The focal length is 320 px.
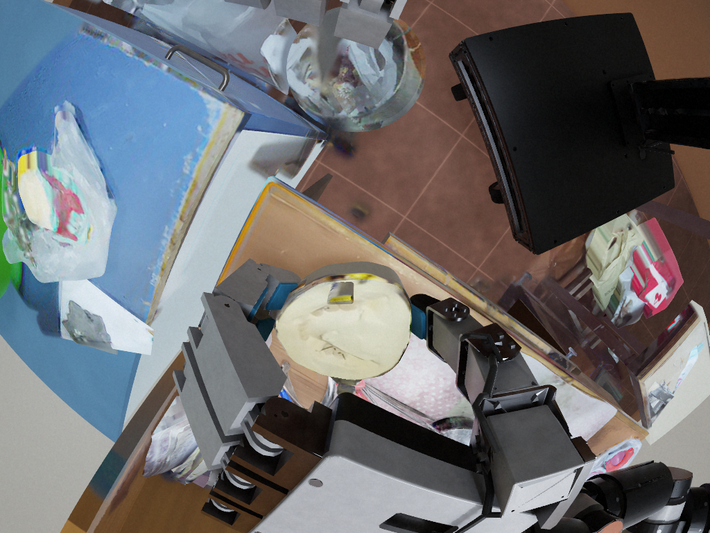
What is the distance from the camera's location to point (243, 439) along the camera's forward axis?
10.6cm

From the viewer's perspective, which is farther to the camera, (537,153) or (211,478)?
(537,153)

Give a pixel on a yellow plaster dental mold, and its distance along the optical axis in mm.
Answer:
[343, 307], 214 mm

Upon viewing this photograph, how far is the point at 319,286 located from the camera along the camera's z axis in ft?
0.668

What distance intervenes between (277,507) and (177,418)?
0.682 feet

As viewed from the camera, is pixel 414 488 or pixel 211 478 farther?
pixel 211 478

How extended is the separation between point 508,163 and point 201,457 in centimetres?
77.7

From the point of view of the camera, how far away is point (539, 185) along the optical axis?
0.614m

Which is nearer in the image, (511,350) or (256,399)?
(256,399)

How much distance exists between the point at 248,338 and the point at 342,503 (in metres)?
0.079

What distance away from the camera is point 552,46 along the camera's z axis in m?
0.492

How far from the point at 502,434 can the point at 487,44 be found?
698 mm

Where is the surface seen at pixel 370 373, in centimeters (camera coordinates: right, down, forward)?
(1.2, 8.2, 23.6)

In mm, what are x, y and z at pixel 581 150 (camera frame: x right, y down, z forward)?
(526, -270, 575)

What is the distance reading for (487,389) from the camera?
0.116 metres

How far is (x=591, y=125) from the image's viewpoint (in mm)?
550

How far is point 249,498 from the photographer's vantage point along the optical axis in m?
0.109

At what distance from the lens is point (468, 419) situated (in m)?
0.363
